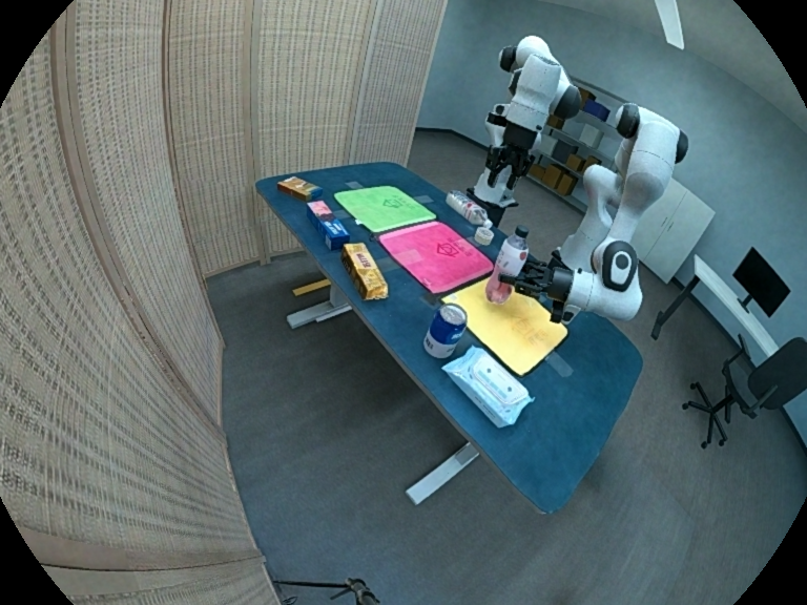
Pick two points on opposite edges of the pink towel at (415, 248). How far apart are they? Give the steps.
Physical span ≈ 35.2 cm
Edge pixels: (374, 230), (481, 279)
Apparent span = √((481 - 374)² + (279 - 230)²) = 118 px
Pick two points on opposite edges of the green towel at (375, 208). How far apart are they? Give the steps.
Physical span ≈ 35.3 cm
Edge pixels: (338, 204), (437, 216)
Apparent span = √((437 - 338)² + (216 - 204)²) = 100 px
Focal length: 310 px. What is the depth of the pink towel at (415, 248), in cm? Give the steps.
Depth = focal length · physical span / apparent span = 310 · 35.2 / 118 = 92.5 cm
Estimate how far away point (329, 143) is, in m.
1.431
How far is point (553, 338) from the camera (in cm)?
74.9
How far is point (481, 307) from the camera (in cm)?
77.7
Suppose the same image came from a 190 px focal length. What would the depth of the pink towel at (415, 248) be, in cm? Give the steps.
Depth = focal length · physical span / apparent span = 190 · 35.2 / 118 = 56.7 cm
